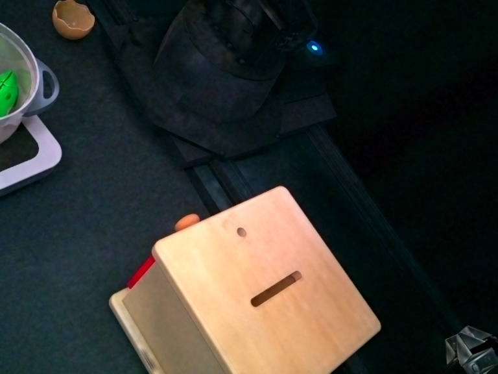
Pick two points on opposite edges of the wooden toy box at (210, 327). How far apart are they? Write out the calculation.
True span ≈ 18.4 cm
Edges: (147, 371), (327, 246)
Span in the image = √((327 - 147)² + (371 - 246)²) = 219 px
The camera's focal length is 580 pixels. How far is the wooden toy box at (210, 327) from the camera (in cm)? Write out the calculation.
Depth = focal length × true span / span in the image = 580 × 18.4 / 219 = 48.7 cm
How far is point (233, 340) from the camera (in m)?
0.412
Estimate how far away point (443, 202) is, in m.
0.651
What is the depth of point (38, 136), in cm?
51.2
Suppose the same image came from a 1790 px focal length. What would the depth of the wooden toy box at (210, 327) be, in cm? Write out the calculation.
Depth = focal length × true span / span in the image = 1790 × 18.4 / 219 = 150.4 cm
